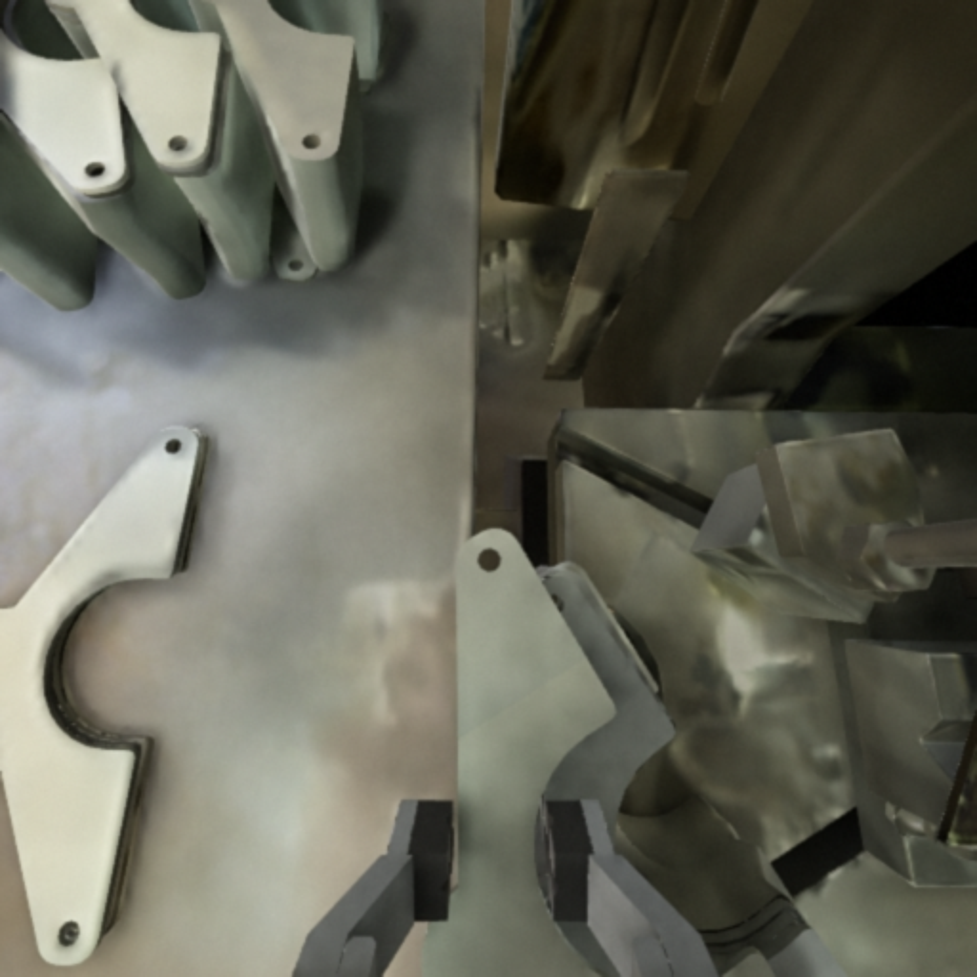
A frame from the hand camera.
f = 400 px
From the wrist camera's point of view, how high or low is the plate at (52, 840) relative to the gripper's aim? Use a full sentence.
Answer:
The vertical component of the plate at (52, 840)'s offset from the gripper axis, in the wrist image, is 4.0 centimetres down.
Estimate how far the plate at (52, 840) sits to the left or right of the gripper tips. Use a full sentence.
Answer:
The sideways correction needed to align the end effector with the plate at (52, 840) is 16.5 centimetres to the left.
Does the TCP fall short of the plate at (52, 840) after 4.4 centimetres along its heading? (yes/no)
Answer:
no
